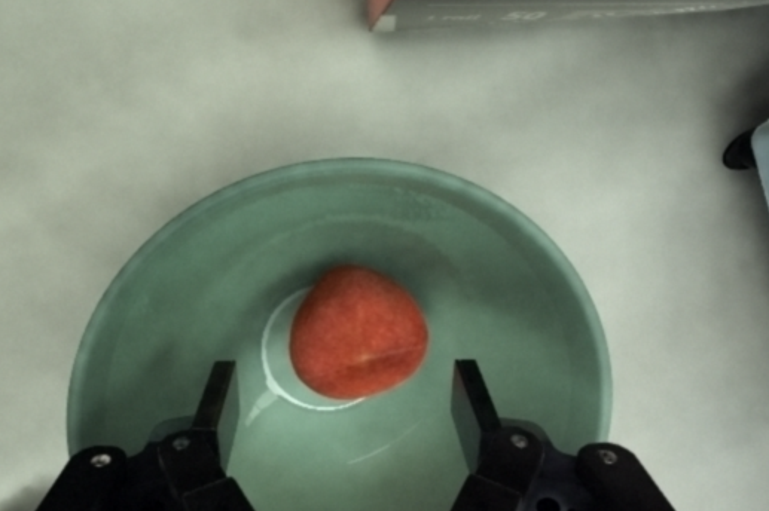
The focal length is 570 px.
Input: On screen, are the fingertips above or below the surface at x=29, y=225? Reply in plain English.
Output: In the shot, the fingertips are below the surface at x=29, y=225.
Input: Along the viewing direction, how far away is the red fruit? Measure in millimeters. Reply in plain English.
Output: Close to 200 millimeters.
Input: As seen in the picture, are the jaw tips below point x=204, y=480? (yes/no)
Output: No.
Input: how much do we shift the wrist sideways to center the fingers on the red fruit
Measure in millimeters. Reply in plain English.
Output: 4 millimeters right.
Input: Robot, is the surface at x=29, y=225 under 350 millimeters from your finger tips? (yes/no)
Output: yes
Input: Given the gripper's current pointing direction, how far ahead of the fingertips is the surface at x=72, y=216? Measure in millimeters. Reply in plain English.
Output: Around 60 millimeters to go.
